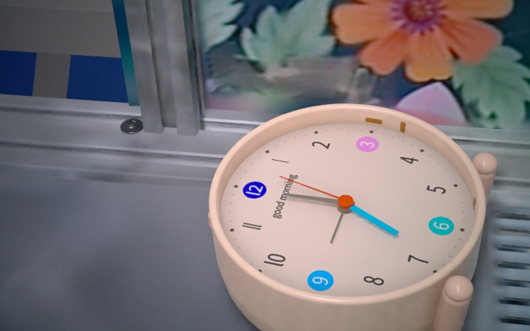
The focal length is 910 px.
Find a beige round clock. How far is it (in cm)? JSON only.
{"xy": [299, 225], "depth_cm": 39.4}
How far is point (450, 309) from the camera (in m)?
0.361
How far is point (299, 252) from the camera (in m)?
0.384
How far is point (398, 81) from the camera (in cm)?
48.9
